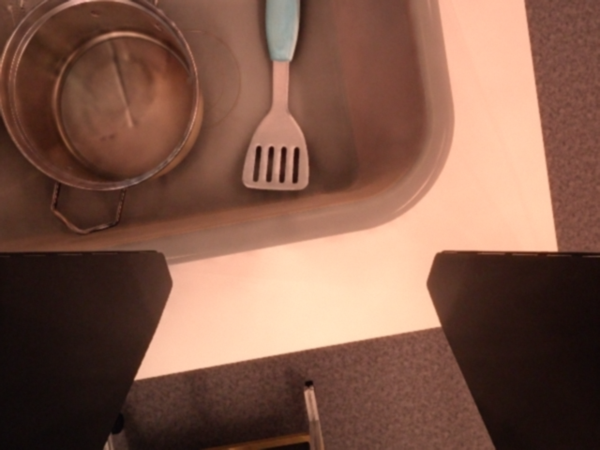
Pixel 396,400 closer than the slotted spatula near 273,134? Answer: No
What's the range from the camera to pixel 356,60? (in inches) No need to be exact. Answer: 7 in
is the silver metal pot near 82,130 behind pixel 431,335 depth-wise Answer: No
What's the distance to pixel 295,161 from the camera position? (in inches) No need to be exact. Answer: 8 in
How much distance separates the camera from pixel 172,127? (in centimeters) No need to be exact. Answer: 21 cm
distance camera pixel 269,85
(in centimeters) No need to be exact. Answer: 21 cm
